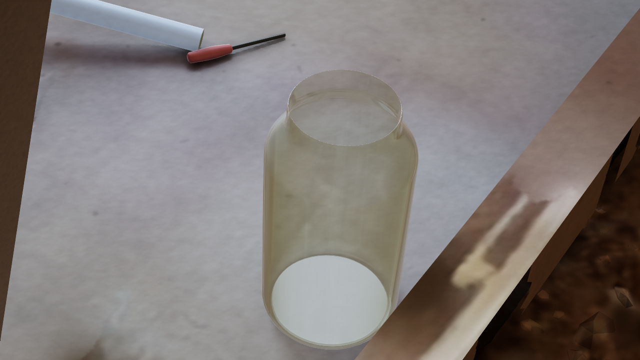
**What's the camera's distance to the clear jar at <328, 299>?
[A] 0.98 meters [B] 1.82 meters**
A

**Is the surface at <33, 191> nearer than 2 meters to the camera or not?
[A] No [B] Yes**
B

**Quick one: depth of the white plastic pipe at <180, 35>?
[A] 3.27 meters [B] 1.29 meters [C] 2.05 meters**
B

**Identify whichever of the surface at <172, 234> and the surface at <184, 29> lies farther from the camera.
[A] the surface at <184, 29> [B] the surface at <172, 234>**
A

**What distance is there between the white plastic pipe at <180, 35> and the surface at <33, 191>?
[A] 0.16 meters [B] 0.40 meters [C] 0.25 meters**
C

